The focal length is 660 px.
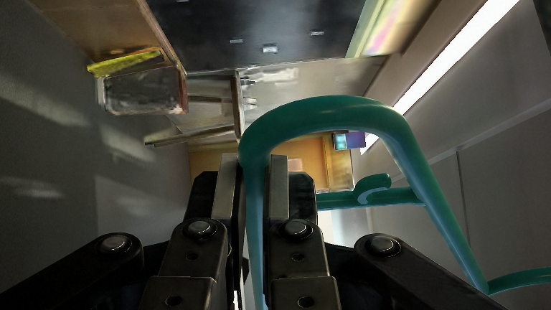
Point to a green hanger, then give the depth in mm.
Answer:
(396,131), 162 mm

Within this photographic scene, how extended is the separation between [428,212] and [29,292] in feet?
0.45

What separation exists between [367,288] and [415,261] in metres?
0.01

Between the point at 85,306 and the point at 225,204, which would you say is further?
the point at 225,204

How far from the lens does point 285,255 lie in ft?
0.45

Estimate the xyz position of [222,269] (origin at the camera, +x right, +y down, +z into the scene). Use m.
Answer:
(-0.011, 0.024, 0.136)

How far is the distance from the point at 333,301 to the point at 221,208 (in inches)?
1.93

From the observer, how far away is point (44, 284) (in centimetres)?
12.8

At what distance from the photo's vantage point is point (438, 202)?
0.688ft

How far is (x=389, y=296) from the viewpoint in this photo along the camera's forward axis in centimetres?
13.1

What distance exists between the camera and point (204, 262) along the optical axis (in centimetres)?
13.3

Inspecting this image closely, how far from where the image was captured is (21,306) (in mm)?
122

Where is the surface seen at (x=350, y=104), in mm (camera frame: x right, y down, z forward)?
(18, -12, 154)

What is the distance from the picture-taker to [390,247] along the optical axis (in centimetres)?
13.7

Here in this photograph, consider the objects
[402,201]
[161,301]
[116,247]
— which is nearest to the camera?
[161,301]

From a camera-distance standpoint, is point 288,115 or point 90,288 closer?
point 90,288

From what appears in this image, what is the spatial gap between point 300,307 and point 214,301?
1.8 cm

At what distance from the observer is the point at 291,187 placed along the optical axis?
0.17 m
